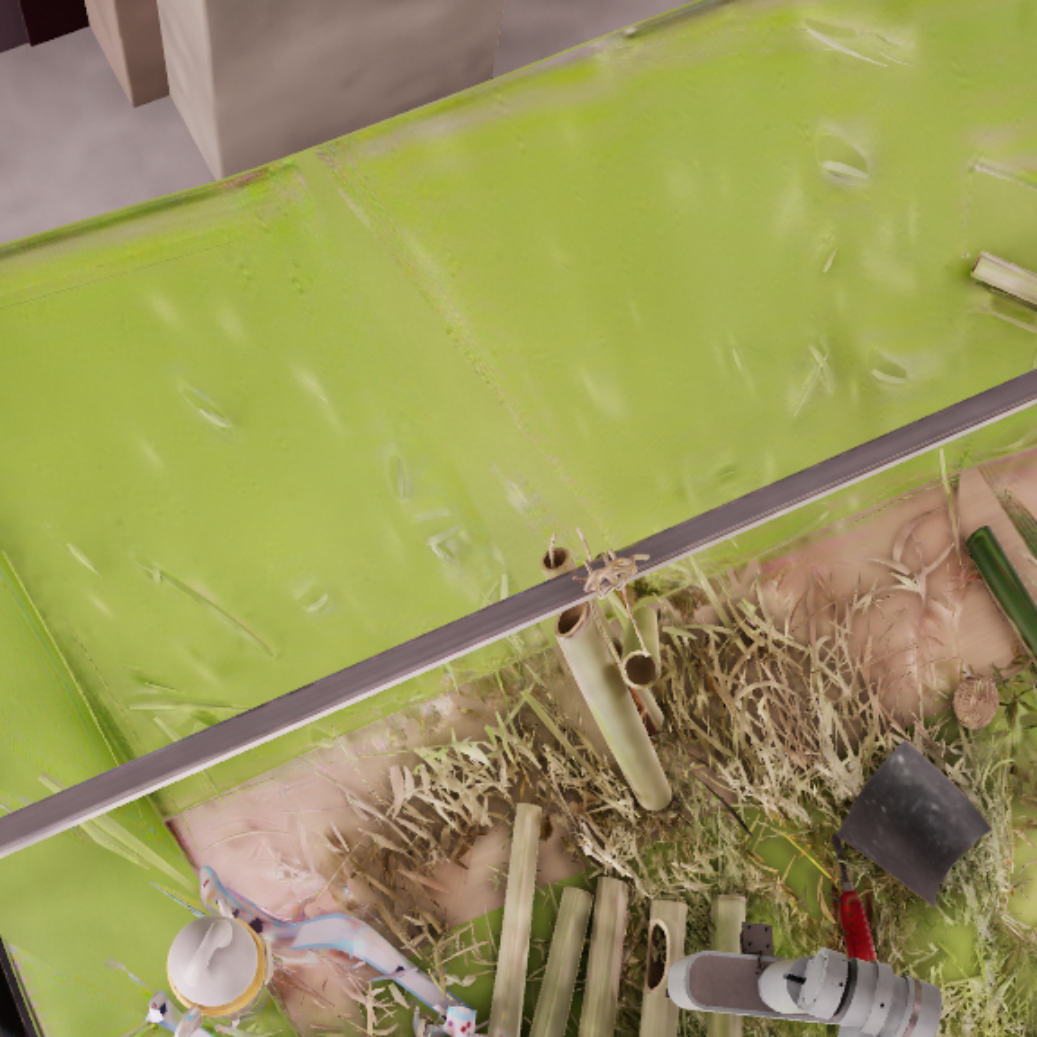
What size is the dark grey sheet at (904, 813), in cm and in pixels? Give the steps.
Physical size ≈ 11.4 cm
Opposite edges: (866, 785), (961, 855)
Apparent size = √((961 − 866)² + (855 − 785)²) = 118 px
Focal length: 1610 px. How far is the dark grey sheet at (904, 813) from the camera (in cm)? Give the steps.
Distance = focal length × physical size / apparent size = 1610 × 11.4 / 118 = 155.5 cm
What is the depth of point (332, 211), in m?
1.807
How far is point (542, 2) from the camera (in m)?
2.878
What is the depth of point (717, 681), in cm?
165.0
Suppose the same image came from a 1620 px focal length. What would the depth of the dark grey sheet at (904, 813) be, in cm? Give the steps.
Distance = focal length × physical size / apparent size = 1620 × 11.4 / 118 = 156.5 cm
